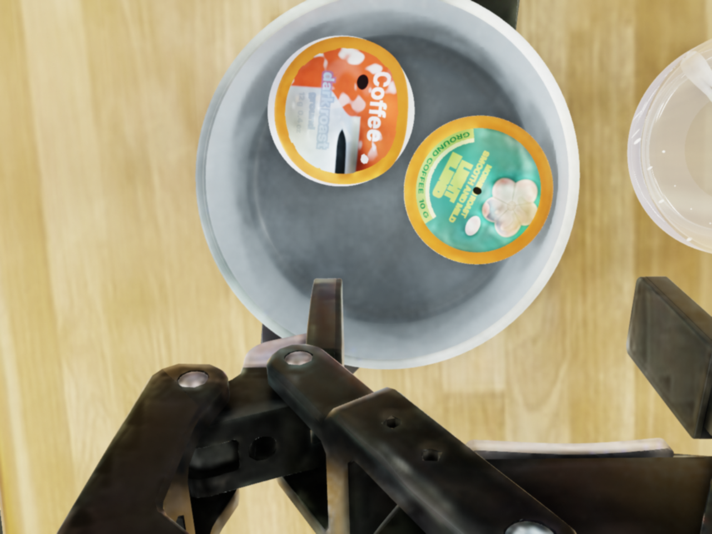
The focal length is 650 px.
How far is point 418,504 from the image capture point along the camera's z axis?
0.082 metres

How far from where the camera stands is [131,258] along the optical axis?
0.286m

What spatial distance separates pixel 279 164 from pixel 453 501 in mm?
210

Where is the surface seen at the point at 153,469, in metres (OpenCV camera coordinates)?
(-0.029, 0.029, 0.092)

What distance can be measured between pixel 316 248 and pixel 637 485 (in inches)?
7.74

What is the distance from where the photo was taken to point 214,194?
22.8 cm

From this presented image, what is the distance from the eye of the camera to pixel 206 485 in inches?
4.57

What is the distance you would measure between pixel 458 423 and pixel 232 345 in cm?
10.4

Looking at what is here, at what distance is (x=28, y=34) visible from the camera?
277 millimetres

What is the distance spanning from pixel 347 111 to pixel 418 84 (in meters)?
0.053

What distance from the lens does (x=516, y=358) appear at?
27.8 centimetres

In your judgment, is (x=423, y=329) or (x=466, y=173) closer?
(x=466, y=173)

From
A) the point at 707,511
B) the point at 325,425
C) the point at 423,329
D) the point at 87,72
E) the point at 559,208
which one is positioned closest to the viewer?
the point at 707,511

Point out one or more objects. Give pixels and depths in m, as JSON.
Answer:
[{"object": "coffee pod", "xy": [369, 99], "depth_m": 0.223}]

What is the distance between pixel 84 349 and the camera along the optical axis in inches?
11.52

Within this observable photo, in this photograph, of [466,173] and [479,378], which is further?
[479,378]

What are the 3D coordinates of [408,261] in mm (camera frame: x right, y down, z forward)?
(22, -2, 273)

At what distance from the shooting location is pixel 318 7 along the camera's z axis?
0.209 m
